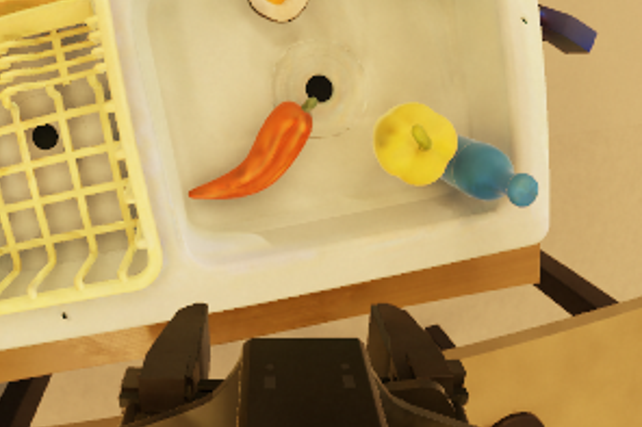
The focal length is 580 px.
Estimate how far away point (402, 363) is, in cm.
15.9
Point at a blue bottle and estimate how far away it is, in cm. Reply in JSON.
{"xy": [473, 165], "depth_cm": 30.3}
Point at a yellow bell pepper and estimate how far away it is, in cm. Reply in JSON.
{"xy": [406, 141], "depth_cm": 29.9}
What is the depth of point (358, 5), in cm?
33.1
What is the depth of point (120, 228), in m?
0.352
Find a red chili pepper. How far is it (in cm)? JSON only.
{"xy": [274, 152], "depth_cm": 33.3}
